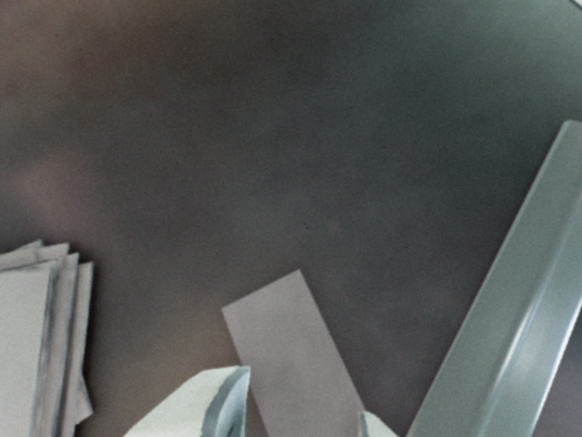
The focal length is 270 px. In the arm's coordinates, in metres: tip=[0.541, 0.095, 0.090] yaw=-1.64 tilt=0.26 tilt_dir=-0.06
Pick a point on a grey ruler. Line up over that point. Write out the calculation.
Grey ruler: at (551, 267)
Going straight down, the gripper lands at: (302, 400)
Gap right in the image: about 0.114 m
Gap up in the image: about 0.052 m
Image right, in the arm's axes = (cos(yaw), sin(yaw)) = (cos(-1.64), sin(-1.64)) = (-0.069, -0.998)
Image up, in the arm's axes = (-sin(yaw), cos(yaw)) = (0.998, -0.069)
Move = gap right * image right + gap up * image up = 0.114 * (-0.069, -0.998) + 0.052 * (0.998, -0.069) = (0.044, -0.117) m
Target = tip + move = (0.541, 0.095) + (0.044, -0.117) = (0.585, -0.022) m
Length of the move = sqrt(0.044^2 + (-0.117)^2) = 0.125 m
Lined up to begin with (within 0.02 m)? 0.125 >= 0.02, so no
